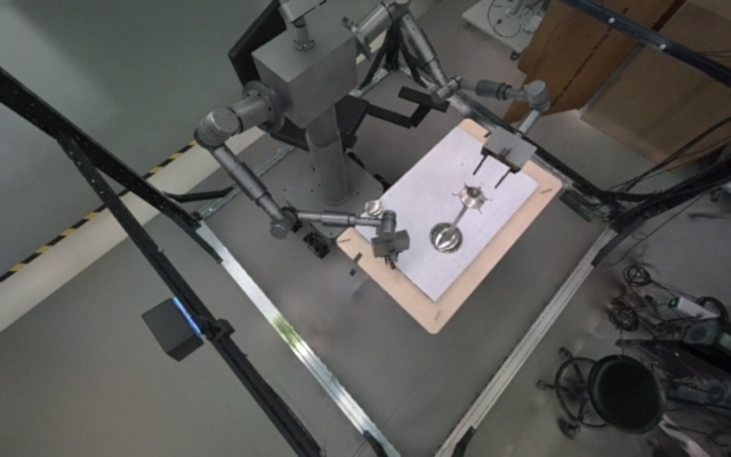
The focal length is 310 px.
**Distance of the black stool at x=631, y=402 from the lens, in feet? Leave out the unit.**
4.4

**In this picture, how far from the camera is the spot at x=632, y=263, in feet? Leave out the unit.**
6.7

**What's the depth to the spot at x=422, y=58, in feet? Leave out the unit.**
4.0

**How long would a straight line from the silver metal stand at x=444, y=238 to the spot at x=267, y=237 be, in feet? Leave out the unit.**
4.2

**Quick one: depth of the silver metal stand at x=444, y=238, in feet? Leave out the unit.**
4.6

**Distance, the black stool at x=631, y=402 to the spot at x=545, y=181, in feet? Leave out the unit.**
3.4

